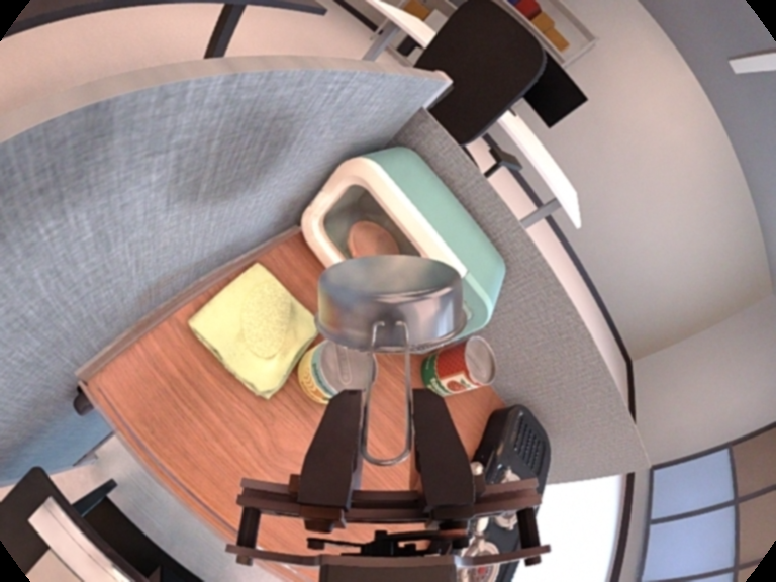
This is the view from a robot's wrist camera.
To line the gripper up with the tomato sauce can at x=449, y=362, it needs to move 7.7 cm to the right.
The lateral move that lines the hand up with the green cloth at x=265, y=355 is 12.2 cm to the left.
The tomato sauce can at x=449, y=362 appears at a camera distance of 38.6 cm.
